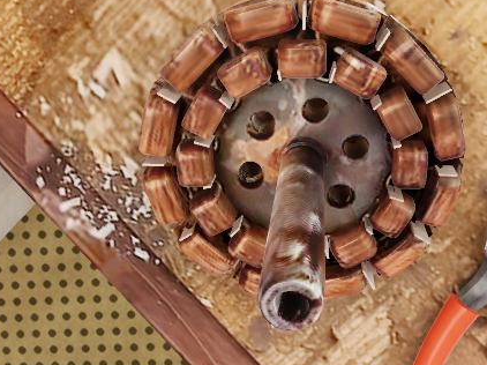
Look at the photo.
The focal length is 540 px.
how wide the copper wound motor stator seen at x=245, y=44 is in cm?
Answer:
12.3cm
